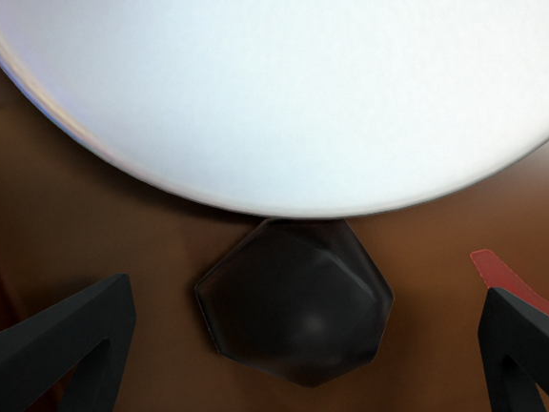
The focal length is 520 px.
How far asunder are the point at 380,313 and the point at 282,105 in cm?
5.9

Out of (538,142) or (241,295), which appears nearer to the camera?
(538,142)

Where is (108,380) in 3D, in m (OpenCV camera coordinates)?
(-0.034, 0.036, 0.107)

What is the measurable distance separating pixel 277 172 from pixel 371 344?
54mm

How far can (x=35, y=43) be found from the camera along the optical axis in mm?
112

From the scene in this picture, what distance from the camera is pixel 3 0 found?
0.112 m

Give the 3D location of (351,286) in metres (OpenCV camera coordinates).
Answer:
(0.019, 0.020, 0.128)

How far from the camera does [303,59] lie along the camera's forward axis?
10.8 centimetres

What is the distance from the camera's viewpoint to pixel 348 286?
0.128 meters

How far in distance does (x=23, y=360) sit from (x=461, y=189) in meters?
0.091

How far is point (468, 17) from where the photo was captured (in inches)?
4.20

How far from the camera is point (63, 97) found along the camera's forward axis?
0.114 metres

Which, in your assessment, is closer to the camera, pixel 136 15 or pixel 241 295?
pixel 136 15

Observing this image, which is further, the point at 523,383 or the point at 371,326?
the point at 371,326

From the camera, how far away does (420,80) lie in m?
0.108

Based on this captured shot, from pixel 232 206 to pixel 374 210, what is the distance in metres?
0.032

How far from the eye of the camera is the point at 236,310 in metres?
0.132
